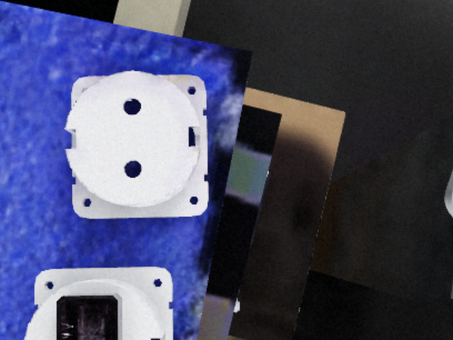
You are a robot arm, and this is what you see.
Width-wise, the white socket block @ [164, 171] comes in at 0.044 meters.
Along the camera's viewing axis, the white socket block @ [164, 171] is 0.182 meters out.
